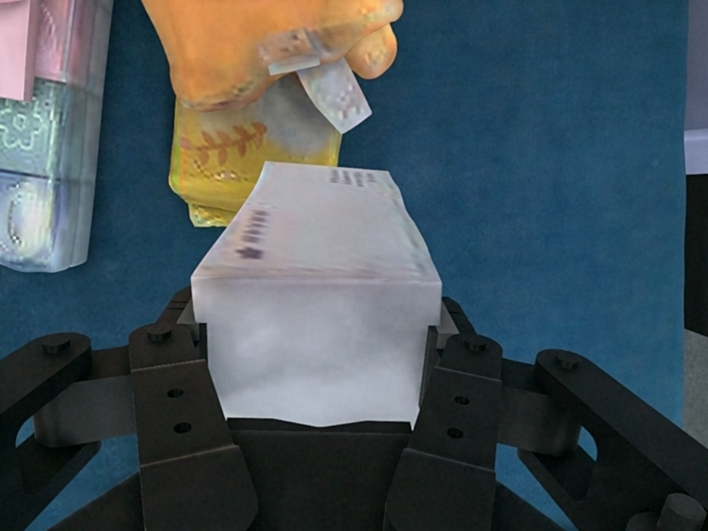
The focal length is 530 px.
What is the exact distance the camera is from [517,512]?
72 mm

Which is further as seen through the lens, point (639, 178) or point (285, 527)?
point (639, 178)

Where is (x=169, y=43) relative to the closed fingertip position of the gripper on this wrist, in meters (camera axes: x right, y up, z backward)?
(-0.075, 0.115, -0.090)

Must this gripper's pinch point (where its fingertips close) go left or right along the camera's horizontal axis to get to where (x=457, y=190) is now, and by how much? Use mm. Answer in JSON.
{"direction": "right", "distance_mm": 83}

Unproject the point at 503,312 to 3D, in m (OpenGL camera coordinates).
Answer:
(0.109, -0.035, -0.387)

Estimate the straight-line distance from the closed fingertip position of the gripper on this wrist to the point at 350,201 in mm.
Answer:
45

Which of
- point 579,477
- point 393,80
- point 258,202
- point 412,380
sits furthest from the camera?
point 393,80

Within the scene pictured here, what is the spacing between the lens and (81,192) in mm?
335

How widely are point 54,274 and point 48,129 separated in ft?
0.345

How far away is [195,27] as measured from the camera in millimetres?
233

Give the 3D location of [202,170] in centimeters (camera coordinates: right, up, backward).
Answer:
(-9.0, 5.6, -31.4)

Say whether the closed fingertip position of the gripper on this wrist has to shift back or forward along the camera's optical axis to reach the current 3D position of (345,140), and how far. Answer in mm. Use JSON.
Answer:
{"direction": "forward", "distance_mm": 209}

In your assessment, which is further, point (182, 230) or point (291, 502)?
point (182, 230)

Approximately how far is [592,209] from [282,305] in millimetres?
326

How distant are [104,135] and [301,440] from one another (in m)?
0.332

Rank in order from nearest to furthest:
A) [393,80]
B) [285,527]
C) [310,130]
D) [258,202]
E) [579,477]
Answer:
[285,527]
[579,477]
[258,202]
[310,130]
[393,80]

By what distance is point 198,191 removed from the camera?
320 mm

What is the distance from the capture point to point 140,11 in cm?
34.4

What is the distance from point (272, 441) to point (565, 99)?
35.8cm

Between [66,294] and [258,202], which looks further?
[66,294]

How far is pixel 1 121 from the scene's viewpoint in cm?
30.4

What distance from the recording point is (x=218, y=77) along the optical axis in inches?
9.57

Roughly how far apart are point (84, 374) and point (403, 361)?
0.226 feet

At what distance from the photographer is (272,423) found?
8.8 centimetres

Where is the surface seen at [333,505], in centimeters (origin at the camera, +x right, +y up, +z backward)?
(-0.3, -3.2, -7.1)

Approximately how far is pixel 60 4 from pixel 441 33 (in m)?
0.232

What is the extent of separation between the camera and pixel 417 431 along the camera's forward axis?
7.8 centimetres
